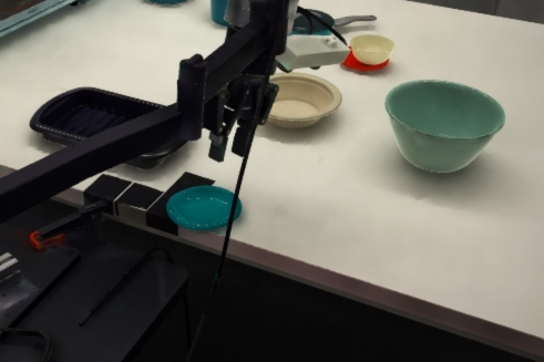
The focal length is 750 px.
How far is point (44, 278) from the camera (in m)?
0.95
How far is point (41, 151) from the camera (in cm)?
113.9
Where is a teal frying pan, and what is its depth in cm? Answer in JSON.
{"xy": [338, 24], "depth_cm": 149.6}
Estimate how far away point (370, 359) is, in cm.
180.2
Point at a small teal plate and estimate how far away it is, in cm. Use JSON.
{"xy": [202, 204], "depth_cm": 102.9}
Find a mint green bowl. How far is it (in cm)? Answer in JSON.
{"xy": [445, 127], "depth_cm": 115.9}
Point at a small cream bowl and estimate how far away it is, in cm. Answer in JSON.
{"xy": [381, 50], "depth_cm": 139.6}
